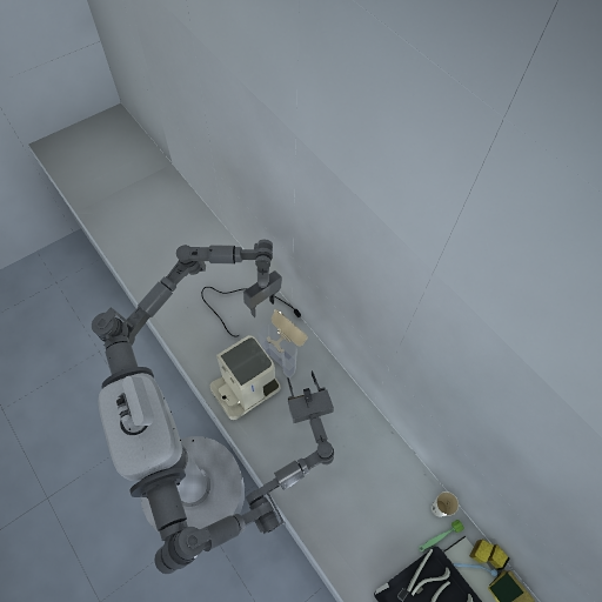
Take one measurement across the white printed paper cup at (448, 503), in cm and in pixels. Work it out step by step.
Physical size ≈ 9.9 cm
Opposite edges: (432, 503), (458, 503)
Size in pixels = 458 − 432 = 26 px
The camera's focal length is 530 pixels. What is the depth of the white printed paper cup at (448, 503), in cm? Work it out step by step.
Distance from the camera = focal length × physical size ÷ size in pixels = 530 × 9.9 ÷ 26 = 201.8 cm
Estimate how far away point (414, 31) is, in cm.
101.9
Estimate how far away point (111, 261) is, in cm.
268.5
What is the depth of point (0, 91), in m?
2.739
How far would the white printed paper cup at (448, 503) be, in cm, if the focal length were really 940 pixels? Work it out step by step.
Distance from the camera = focal length × physical size ÷ size in pixels = 940 × 9.9 ÷ 26 = 357.9 cm
